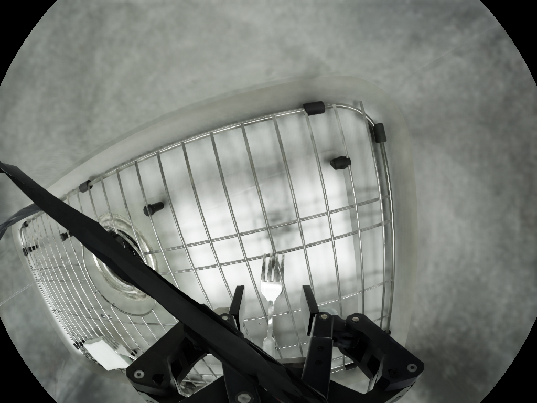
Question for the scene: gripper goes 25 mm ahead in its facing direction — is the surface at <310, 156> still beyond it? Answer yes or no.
yes
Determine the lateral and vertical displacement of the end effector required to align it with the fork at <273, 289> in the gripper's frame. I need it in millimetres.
right by 1 mm / down by 16 mm
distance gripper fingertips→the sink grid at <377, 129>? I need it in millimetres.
169 mm
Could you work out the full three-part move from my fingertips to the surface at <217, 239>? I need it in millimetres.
left by 50 mm / up by 36 mm / forward by 31 mm
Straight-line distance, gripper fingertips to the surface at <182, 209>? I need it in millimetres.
125 mm
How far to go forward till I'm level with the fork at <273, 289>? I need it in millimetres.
31 mm
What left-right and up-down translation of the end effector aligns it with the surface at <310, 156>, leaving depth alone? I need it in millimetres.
right by 37 mm / up by 111 mm
